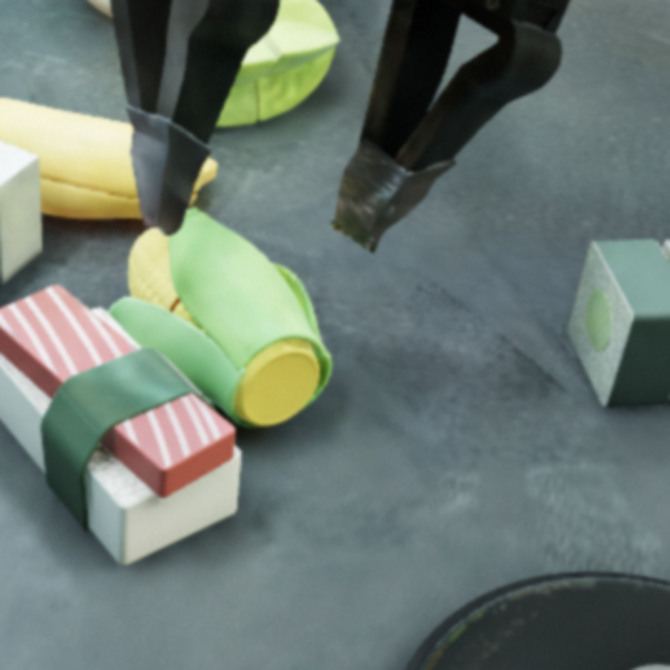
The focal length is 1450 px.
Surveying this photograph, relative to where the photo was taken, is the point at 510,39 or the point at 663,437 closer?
the point at 510,39

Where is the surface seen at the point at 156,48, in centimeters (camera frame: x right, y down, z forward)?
(-4.5, -7.1, 36.4)

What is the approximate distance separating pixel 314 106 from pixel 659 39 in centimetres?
16.6

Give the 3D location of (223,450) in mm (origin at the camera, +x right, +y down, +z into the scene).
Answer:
(-28, 29, 360)

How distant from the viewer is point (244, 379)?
1.263 feet

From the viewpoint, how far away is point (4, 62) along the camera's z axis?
0.55 metres

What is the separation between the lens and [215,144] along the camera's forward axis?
52.3cm

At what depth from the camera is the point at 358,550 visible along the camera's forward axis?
37.9 cm

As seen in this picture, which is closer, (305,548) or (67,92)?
(305,548)

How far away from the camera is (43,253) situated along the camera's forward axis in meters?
0.46

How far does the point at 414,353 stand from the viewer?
44.4cm

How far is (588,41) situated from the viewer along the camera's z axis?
61.4 cm

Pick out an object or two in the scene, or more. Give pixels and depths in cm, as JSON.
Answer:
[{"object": "white block", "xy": [18, 175], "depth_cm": 43.3}]

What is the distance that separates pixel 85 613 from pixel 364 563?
0.240 ft

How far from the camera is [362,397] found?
0.43 metres

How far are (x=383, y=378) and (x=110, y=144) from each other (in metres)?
0.12

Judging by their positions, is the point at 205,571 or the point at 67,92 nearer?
the point at 205,571

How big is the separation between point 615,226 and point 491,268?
0.06 metres
